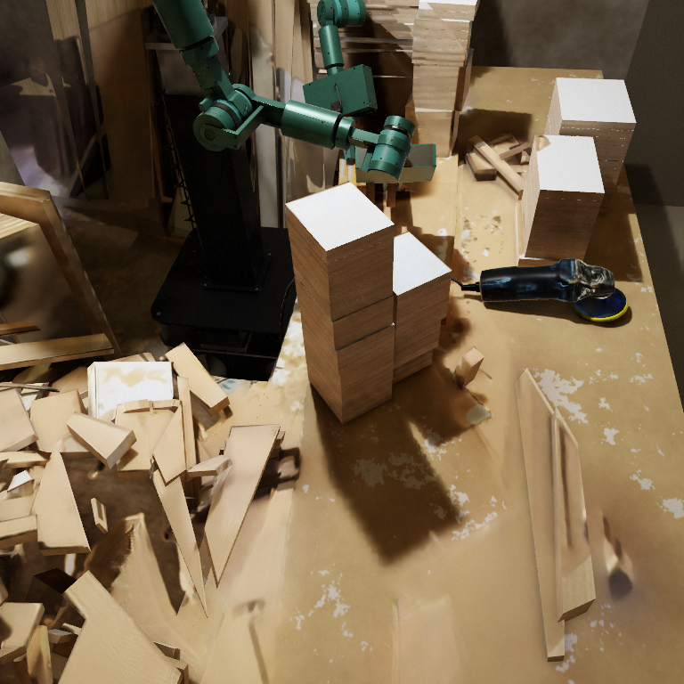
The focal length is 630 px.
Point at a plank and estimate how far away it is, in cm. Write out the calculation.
Position in the image: (569, 508)
Edges: (571, 431), (576, 616)
Size in the image = √((576 − 571)² + (616 − 431)²) = 185 px
Actual size ≈ 28.1 cm
Distance from the camera = focal length × actual size ÷ size in the image = 630 × 28.1 ÷ 185 = 95.7 cm
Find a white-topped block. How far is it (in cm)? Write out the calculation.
Position in the image: (574, 159)
Edges: (535, 166), (599, 169)
Size in the image = √((599 − 535)² + (169 − 166)²) = 64 px
Actual size ≈ 12.1 cm
Distance from the camera = focal length × actual size ÷ size in the image = 630 × 12.1 ÷ 64 = 119.1 cm
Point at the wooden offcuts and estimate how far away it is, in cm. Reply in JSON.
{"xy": [503, 173], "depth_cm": 153.8}
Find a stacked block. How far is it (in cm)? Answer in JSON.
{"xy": [553, 249], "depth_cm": 130.2}
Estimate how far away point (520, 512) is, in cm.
97.9
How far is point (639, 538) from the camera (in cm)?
94.4
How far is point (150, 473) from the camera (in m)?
0.94
